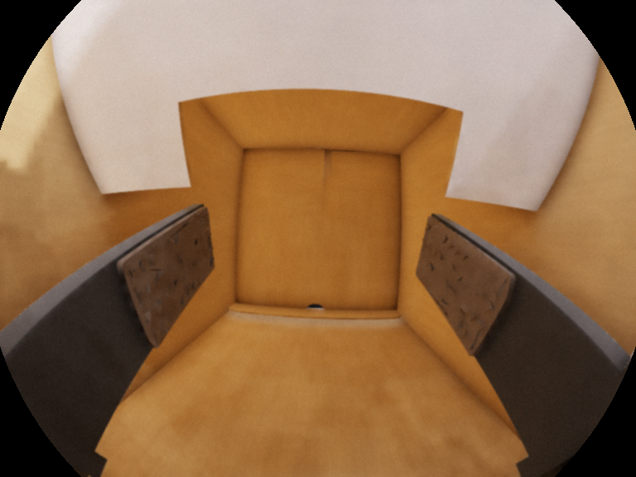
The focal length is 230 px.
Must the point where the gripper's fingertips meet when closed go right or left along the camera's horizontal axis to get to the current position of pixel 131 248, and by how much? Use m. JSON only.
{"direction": "left", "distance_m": 0.041}

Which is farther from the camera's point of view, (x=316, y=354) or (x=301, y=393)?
(x=316, y=354)

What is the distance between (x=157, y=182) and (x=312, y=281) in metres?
0.19

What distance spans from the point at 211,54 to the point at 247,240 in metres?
0.21

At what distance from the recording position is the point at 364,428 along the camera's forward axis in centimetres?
7.4

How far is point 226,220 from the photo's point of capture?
20.9 centimetres

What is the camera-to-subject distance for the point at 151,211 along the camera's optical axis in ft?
0.33

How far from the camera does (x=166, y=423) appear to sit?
0.06 meters

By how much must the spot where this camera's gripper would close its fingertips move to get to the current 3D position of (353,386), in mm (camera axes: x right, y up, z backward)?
(19, -79, -26)

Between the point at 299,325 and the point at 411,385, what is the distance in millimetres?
116

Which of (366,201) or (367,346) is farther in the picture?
(366,201)

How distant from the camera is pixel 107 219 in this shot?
0.225ft

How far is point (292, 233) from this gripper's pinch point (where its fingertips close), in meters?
0.16

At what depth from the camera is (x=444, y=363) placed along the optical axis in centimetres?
12.3

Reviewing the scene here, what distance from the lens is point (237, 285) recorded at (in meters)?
0.24

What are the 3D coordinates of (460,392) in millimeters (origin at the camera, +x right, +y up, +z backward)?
(77, -83, -89)

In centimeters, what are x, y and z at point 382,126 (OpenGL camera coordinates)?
(5.4, 9.5, -17.4)

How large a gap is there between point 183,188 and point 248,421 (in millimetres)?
137

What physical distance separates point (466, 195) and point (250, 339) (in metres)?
0.17

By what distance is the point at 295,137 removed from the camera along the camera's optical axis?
21.1 cm

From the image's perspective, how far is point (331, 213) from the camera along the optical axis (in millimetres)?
238

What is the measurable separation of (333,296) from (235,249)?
4.53 inches

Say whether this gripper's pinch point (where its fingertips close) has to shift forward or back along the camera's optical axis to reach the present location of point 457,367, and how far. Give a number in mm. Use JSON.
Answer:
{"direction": "forward", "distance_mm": 27}

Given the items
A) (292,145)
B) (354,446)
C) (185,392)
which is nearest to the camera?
(354,446)

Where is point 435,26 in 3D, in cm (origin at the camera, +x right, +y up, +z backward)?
(2.5, 4.5, -3.0)

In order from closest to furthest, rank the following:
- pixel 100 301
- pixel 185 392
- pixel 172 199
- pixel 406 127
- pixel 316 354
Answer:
pixel 100 301 → pixel 185 392 → pixel 172 199 → pixel 316 354 → pixel 406 127

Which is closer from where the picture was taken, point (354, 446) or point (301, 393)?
point (354, 446)
